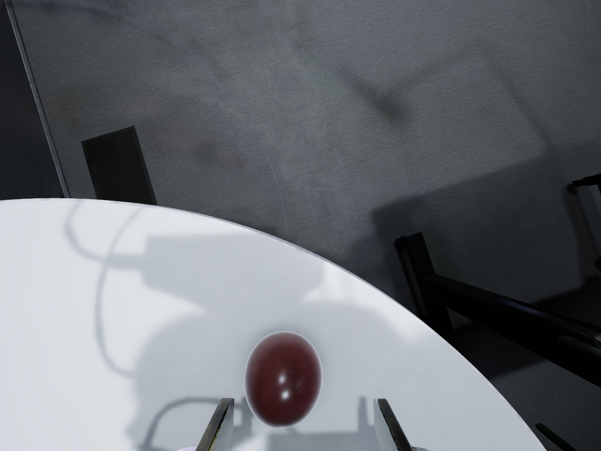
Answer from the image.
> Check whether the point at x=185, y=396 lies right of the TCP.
no
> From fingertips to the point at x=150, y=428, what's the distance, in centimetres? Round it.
The point at x=150, y=428 is 14 centimetres away.
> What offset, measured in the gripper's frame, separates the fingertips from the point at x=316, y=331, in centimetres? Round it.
Go 1 centimetre right, 3 centimetres up and 3 centimetres forward.
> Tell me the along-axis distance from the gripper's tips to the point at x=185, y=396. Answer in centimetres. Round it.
It's 3 centimetres.
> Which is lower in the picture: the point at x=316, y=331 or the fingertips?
In the picture, the fingertips appear lower than the point at x=316, y=331.
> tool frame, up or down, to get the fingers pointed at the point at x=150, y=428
To aim directly at the point at x=150, y=428, the end effector must shift, in its own frame, down.
